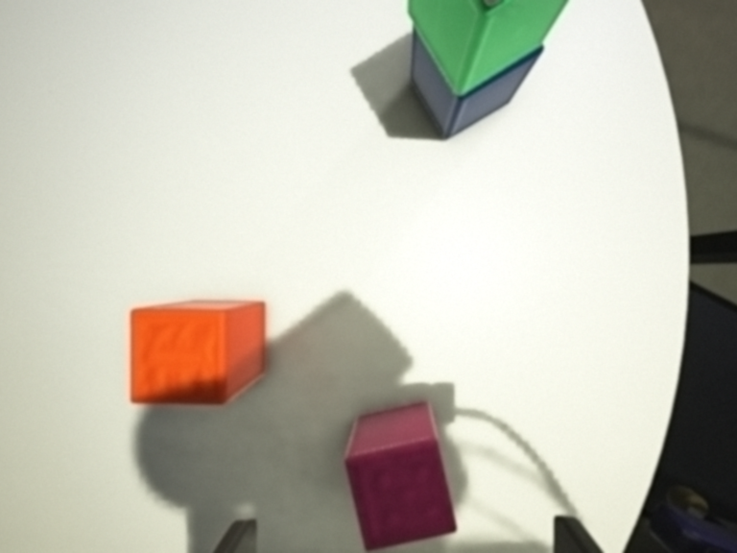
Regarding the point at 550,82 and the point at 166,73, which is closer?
the point at 550,82

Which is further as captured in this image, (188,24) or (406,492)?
(188,24)

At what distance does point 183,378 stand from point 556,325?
234 mm

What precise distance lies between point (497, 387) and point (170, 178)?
27.6 centimetres

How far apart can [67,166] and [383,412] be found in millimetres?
284

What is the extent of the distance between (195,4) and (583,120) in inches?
11.21

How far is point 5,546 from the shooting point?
24.7 cm

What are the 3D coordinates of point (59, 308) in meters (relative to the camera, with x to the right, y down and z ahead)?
(-0.217, 0.023, 0.240)

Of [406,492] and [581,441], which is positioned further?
[581,441]

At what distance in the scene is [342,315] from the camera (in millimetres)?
217

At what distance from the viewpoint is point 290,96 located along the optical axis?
219mm

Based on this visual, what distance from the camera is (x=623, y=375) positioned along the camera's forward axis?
194 mm

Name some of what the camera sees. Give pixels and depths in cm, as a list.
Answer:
- pink block (414, 475): 16.0 cm
- dark blue block (454, 111): 16.9 cm
- orange block (226, 336): 17.3 cm

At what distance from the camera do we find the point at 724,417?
0.595m

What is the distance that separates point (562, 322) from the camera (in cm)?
19.9

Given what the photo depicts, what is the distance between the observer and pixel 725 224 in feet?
2.645

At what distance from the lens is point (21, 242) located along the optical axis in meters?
0.242

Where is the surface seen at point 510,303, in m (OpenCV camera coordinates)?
(0.103, 0.020, 0.203)
